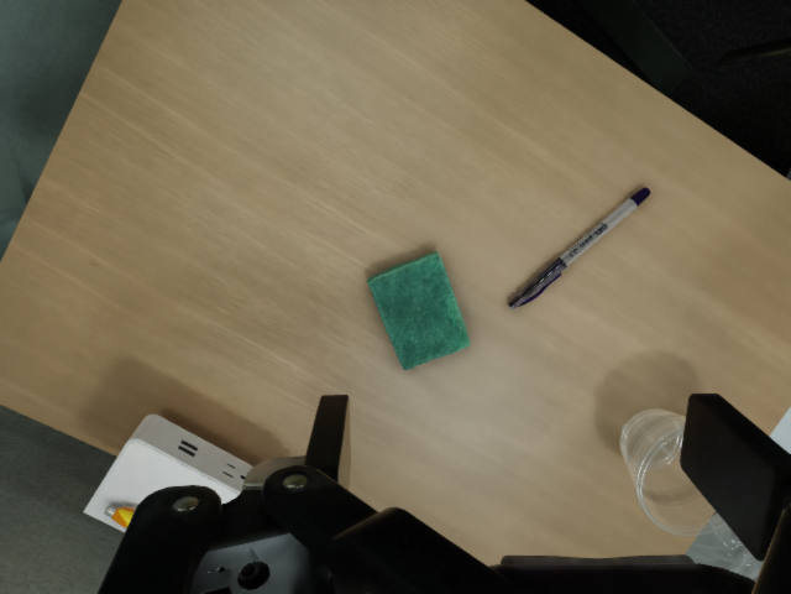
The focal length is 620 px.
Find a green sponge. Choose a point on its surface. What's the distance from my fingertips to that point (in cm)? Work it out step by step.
Where the fingertips would meet: pixel (507, 404), depth ≈ 17.2 cm
Green sponge: pixel (420, 323), depth ≈ 49.6 cm
Ahead = object depth − fingertip depth = 49.6 − 17.2 = 32.4 cm
Right of the fingertips ≈ -1.1 cm
Down from the fingertips ≈ -0.9 cm
Total distance = √(ahead² + right² + down²) = √(32.4² + (-1.1)² + (-0.9)²) = 32.4 cm
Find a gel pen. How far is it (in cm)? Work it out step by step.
Position in the image: (637, 202)
Opposite edges: (563, 261), (649, 189)
Size in the image = √((649 − 563)² + (261 − 189)²) = 112 px
True size ≈ 8.9 cm
Depth = focal length × true size / size in the image = 620 × 8.9 / 112 = 49.3 cm
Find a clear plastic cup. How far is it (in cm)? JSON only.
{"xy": [638, 431], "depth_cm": 51.9}
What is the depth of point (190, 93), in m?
0.460
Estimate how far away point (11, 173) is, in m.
0.759
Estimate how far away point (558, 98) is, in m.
0.484
